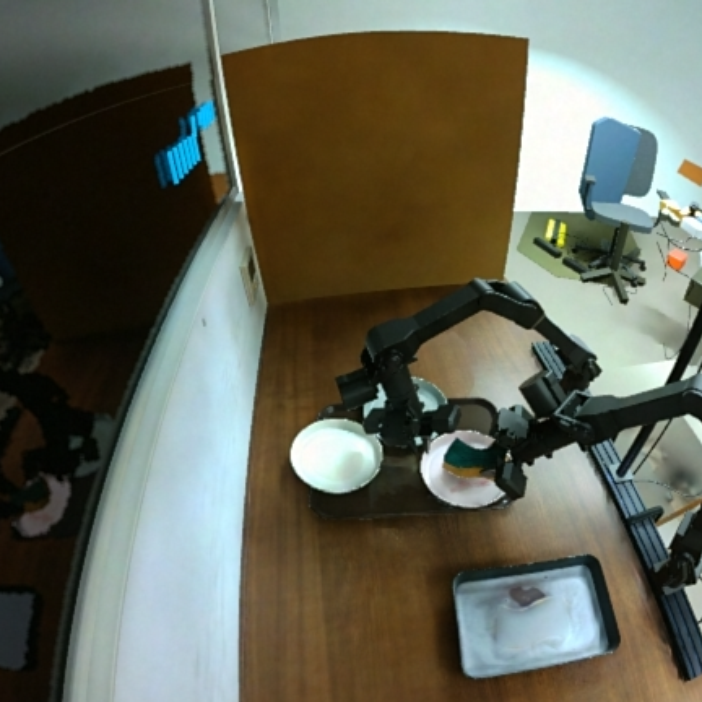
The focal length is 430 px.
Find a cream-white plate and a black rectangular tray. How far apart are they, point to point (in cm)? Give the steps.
Cream-white plate: pixel (340, 446), depth ≈ 90.2 cm
Black rectangular tray: pixel (572, 628), depth ≈ 59.3 cm
Gap across the image ≈ 48.8 cm
Depth gap = 90.2 − 59.3 = 30.9 cm
Distance = √(gap across the image² + depth gap²) = √(48.8² + 30.9²) = 57.8 cm
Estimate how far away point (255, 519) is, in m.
0.794
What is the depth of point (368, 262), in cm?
128.3
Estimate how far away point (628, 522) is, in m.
0.715
